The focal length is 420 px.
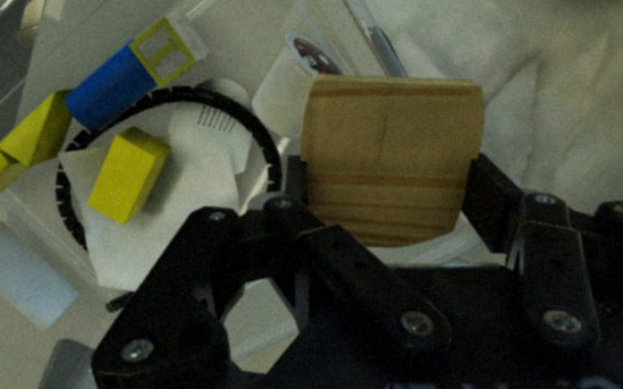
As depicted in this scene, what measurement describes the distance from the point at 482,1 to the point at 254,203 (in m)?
0.21

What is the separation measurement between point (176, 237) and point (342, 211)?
0.07 m

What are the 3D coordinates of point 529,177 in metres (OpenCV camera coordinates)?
(0.152, -0.012, 0.303)

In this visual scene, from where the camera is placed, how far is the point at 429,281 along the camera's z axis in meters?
0.10

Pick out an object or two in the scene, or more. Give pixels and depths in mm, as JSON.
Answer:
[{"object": "yellow wedge", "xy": [51, 125], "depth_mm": 275}, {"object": "wooden plaque", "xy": [400, 142], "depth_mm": 151}]

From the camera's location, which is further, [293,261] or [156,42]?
[156,42]

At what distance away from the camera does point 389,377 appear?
0.232 ft

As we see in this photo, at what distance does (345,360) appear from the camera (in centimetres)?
7.5

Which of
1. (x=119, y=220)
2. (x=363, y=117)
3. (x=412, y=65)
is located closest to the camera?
(x=363, y=117)

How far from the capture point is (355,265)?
8.9 centimetres

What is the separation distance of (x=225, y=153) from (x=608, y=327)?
250 millimetres

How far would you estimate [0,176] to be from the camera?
286mm

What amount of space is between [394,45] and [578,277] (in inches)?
8.46

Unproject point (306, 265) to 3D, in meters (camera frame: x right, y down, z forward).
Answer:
(-0.001, 0.017, 0.098)

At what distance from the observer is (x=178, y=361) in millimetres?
71

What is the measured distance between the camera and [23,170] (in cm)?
30.6

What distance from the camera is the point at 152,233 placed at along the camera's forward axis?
324 mm

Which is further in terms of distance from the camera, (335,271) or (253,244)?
(253,244)
